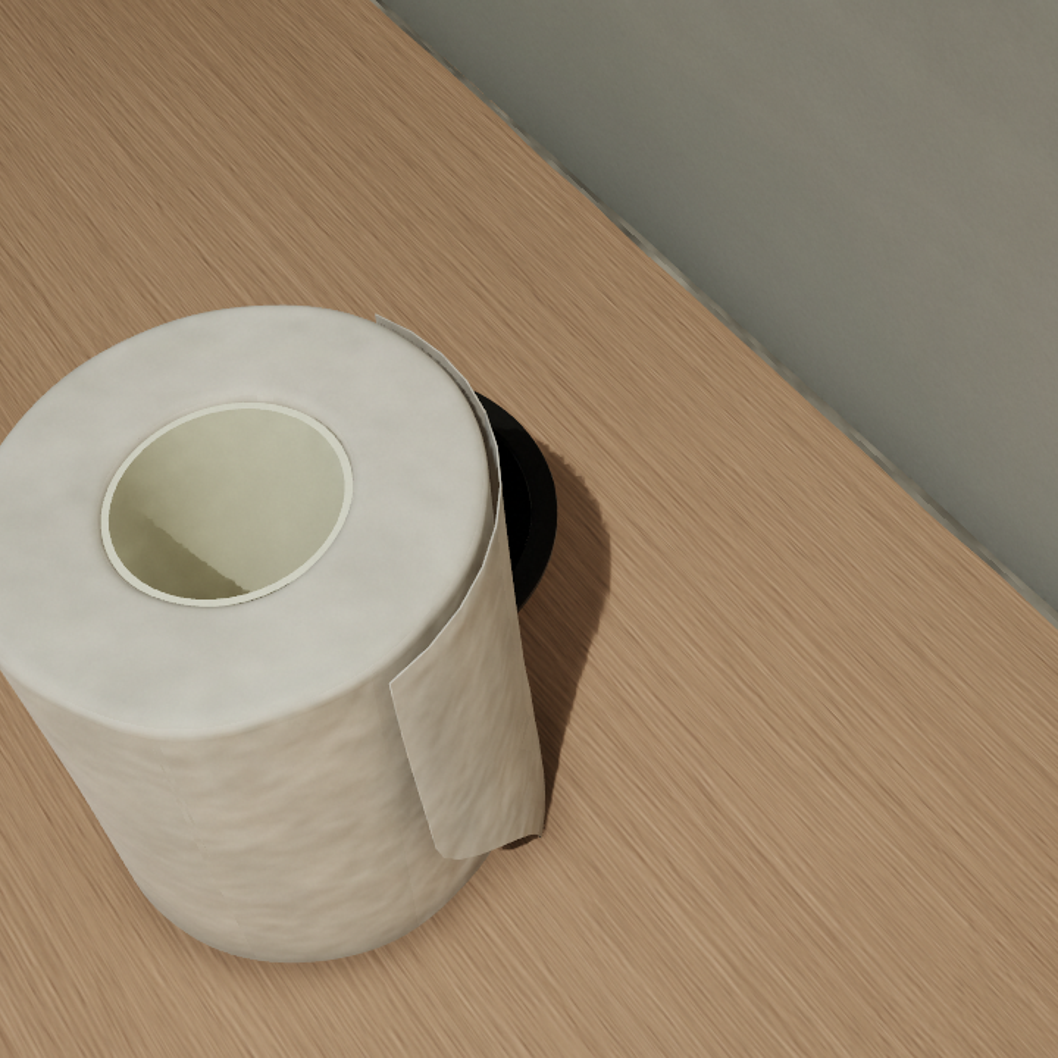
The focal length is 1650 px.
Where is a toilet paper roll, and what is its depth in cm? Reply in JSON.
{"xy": [341, 572], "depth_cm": 24.0}
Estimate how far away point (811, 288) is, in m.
0.366
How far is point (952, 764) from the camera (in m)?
0.329
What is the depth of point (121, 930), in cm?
31.3
